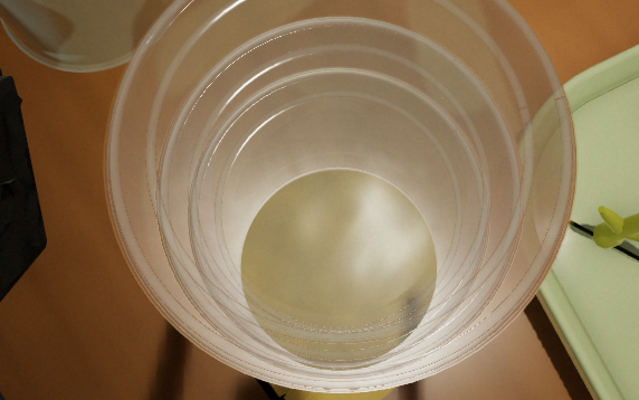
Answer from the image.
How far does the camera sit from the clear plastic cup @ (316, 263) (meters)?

0.09 meters

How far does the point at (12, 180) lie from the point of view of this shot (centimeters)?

8 centimeters

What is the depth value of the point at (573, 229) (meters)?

0.28 meters

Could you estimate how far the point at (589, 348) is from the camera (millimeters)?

267 millimeters

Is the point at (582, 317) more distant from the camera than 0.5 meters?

no

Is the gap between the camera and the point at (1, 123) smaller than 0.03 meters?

no

